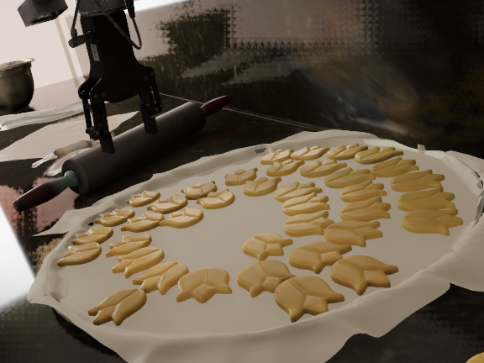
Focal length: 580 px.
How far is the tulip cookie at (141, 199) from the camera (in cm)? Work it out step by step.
Actual span ≈ 3.6 cm
Edges: (130, 205), (157, 191)
Span in the image = √((157 − 130)² + (205 − 191)²) = 30 px
Depth = focal length × actual span / span in the image = 580 × 3.6 / 30 = 69.6 cm
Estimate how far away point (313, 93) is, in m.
0.778
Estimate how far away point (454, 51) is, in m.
0.537
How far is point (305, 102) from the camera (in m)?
0.805
